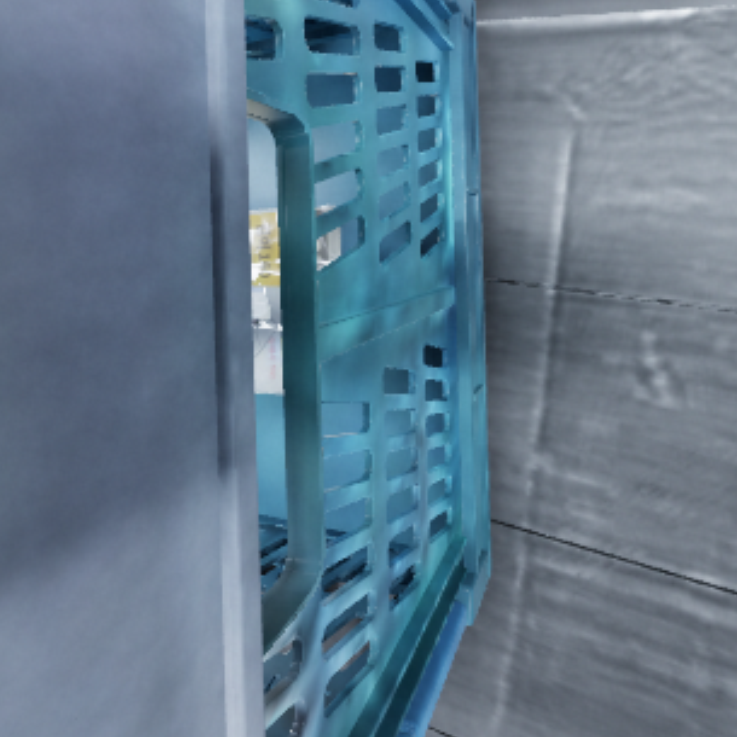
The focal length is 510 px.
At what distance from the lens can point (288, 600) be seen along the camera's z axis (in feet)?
0.284

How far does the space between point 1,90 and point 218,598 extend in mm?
52

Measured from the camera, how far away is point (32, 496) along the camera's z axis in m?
0.044

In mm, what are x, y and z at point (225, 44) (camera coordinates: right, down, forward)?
(-15, -36, 49)

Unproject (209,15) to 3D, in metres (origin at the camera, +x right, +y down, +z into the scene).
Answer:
(-0.017, -0.039, 0.049)

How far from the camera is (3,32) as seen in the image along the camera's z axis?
3.4cm

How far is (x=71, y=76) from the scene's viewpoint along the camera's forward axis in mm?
39

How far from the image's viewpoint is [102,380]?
47 millimetres

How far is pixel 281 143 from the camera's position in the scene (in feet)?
0.247

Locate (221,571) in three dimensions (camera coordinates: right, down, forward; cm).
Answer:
(-1.5, 1.9, 6.4)

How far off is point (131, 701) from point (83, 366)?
0.030 metres

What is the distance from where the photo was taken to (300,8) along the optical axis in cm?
7.4

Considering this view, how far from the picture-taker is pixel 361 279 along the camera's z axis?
0.336 feet

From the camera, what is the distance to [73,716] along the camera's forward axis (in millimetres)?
51
